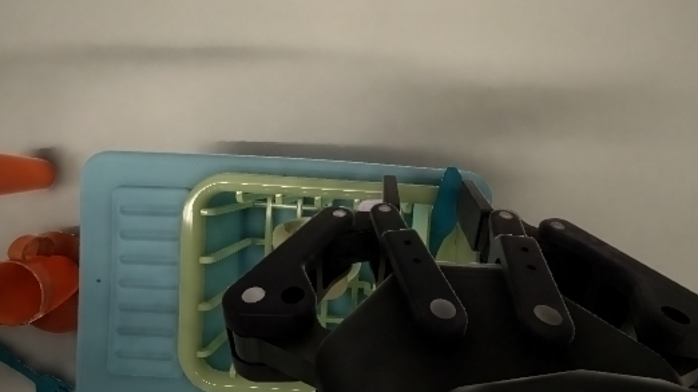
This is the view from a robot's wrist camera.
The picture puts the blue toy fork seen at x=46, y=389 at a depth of 33.5 centimeters.
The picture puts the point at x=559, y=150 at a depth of 27.7 centimeters.
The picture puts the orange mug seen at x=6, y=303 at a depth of 30.4 centimeters.
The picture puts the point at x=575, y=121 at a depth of 27.4 centimeters.
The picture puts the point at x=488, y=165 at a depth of 28.5 centimeters.
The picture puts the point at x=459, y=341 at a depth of 6.9 centimeters.
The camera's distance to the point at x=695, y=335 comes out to 7.0 centimeters.
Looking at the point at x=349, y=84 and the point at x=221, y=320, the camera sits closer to the point at x=221, y=320.
